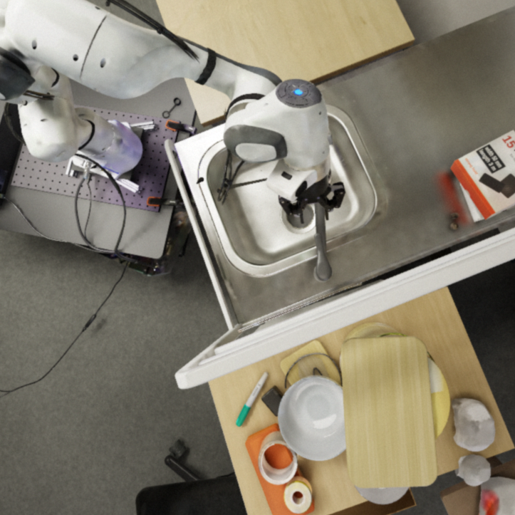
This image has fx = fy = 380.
| true width of the wooden board @ column 384, row 424 | 15.1 cm |
